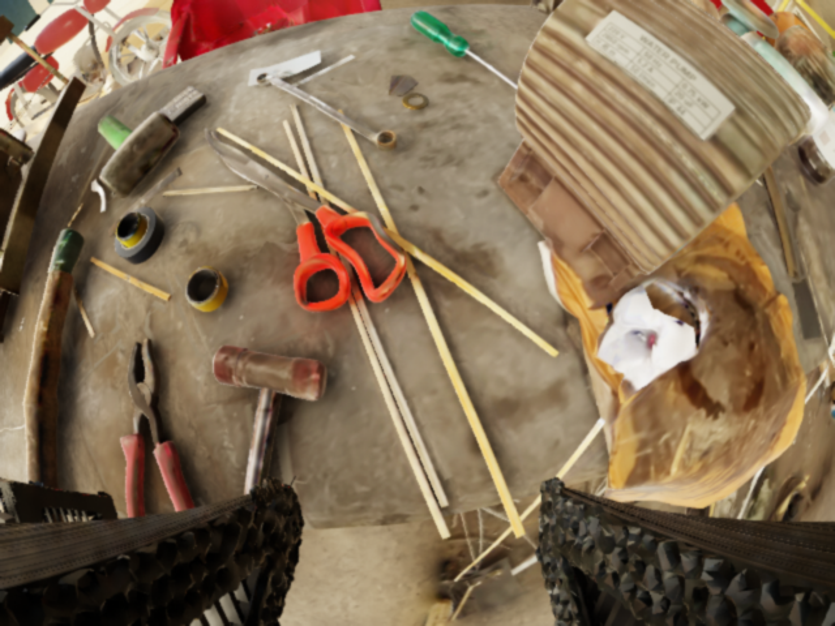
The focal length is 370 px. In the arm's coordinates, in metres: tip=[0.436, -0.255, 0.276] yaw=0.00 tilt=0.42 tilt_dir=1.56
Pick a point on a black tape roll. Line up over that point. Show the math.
Black tape roll: pixel (153, 218)
Where the gripper would land: (416, 457)
Gap right in the picture ≈ -0.254 m
Gap up in the picture ≈ 0.195 m
Picture right, in the arm's axes = (cos(yaw), sin(yaw)) = (cos(0.00), sin(0.00)) = (1.000, 0.000)
Picture up, in the arm's axes = (-sin(yaw), cos(yaw)) = (0.000, 1.000)
Move = gap right × picture right + gap up × picture up = -0.254 × (1.000, 0.000) + 0.195 × (0.000, 1.000) = (-0.254, 0.195) m
Goal = tip + move = (0.436, -0.255) + (-0.254, 0.195) = (0.182, -0.060) m
Distance to move = √((-0.254)² + 0.195²) = 0.320 m
Lined up before moving (within 0.02 m)? 0.320 ≥ 0.02, so no
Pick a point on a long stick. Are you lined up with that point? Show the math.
Long stick: pixel (435, 509)
Where the gripper would land: (416, 457)
Gap right in the picture ≈ 0.013 m
Gap up in the picture ≈ -0.037 m
Picture right, in the arm's axes = (cos(yaw), sin(yaw)) = (cos(0.00), sin(0.00)) = (1.000, 0.000)
Picture up, in the arm's axes = (-sin(yaw), cos(yaw)) = (0.000, 1.000)
Move = gap right × picture right + gap up × picture up = 0.013 × (1.000, 0.000) + (-0.037) × (0.000, 1.000) = (0.013, -0.037) m
Goal = tip + move = (0.436, -0.255) + (0.013, -0.037) = (0.449, -0.292) m
Distance to move = √(0.013² + (-0.037)²) = 0.039 m
Lined up (within 0.02 m)? 0.039 ≥ 0.02, so no
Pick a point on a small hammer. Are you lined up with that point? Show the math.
Small hammer: pixel (272, 367)
Where the gripper would land: (416, 457)
Gap right in the picture ≈ -0.098 m
Gap up in the picture ≈ 0.058 m
Picture right, in the arm's axes = (cos(yaw), sin(yaw)) = (cos(0.00), sin(0.00)) = (1.000, 0.000)
Picture up, in the arm's axes = (-sin(yaw), cos(yaw)) = (0.000, 1.000)
Move = gap right × picture right + gap up × picture up = -0.098 × (1.000, 0.000) + 0.058 × (0.000, 1.000) = (-0.098, 0.058) m
Goal = tip + move = (0.436, -0.255) + (-0.098, 0.058) = (0.338, -0.197) m
Distance to move = √((-0.098)² + 0.058²) = 0.114 m
Lined up (within 0.02 m)? 0.114 ≥ 0.02, so no
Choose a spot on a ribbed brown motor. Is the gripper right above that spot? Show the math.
Ribbed brown motor: pixel (608, 123)
Where the gripper would land: (416, 457)
Gap right in the picture ≈ 0.110 m
Gap up in the picture ≈ 0.179 m
Picture right, in the arm's axes = (cos(yaw), sin(yaw)) = (cos(0.00), sin(0.00)) = (1.000, 0.000)
Picture up, in the arm's axes = (-sin(yaw), cos(yaw)) = (0.000, 1.000)
Move = gap right × picture right + gap up × picture up = 0.110 × (1.000, 0.000) + 0.179 × (0.000, 1.000) = (0.110, 0.179) m
Goal = tip + move = (0.436, -0.255) + (0.110, 0.179) = (0.546, -0.076) m
Distance to move = √(0.110² + 0.179²) = 0.210 m
Lined up (within 0.02 m)? 0.210 ≥ 0.02, so no
